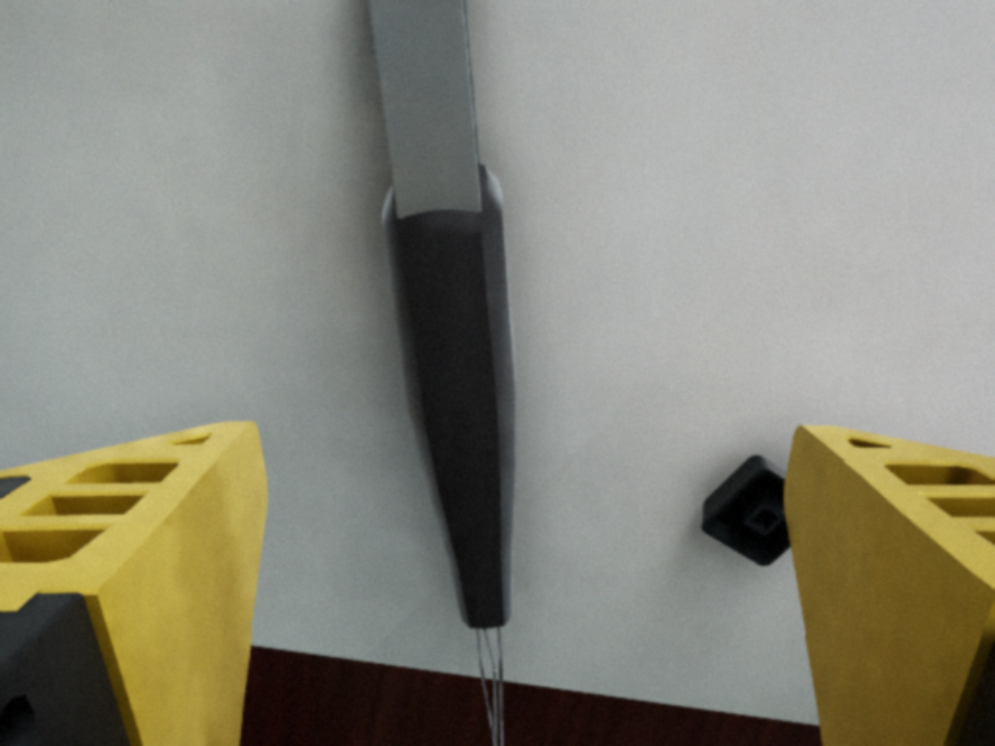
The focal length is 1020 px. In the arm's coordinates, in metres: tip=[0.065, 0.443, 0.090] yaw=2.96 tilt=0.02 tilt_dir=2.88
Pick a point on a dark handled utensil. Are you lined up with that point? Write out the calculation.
Dark handled utensil: at (474, 448)
Going straight down, the gripper lands at: (516, 339)
Error right in the image ≈ -0.007 m
Error up in the image ≈ -0.006 m
Image right, in the arm's axes = (cos(yaw), sin(yaw)) = (cos(2.96), sin(2.96)) = (-0.984, 0.181)
Image up, in the arm's axes = (-sin(yaw), cos(yaw)) = (-0.181, -0.984)
Move = error right * image right + error up * image up = -0.007 * (-0.984, 0.181) + (-0.006) * (-0.181, -0.984) = (0.008, 0.005) m
New position = tip + move = (0.065, 0.443) + (0.008, 0.005) = (0.073, 0.448) m
Length of the move = sqrt(0.008^2 + 0.005^2) = 0.009 m
Lined up (within 0.02 m)? 0.009 < 0.02, so yes
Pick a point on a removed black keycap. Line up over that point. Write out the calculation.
Removed black keycap: at (754, 505)
Going straight down, the gripper lands at: (516, 339)
Error right in the image ≈ 0.045 m
Error up in the image ≈ -0.033 m
Image right, in the arm's axes = (cos(yaw), sin(yaw)) = (cos(2.96), sin(2.96)) = (-0.984, 0.181)
Image up, in the arm's axes = (-sin(yaw), cos(yaw)) = (-0.181, -0.984)
Move = error right * image right + error up * image up = 0.045 * (-0.984, 0.181) + (-0.033) * (-0.181, -0.984) = (-0.038, 0.041) m
New position = tip + move = (0.065, 0.443) + (-0.038, 0.041) = (0.027, 0.484) m
Length of the move = sqrt((-0.038)^2 + 0.041^2) = 0.056 m
Lined up before moving (within 0.02 m)? 0.056 >= 0.02, so no
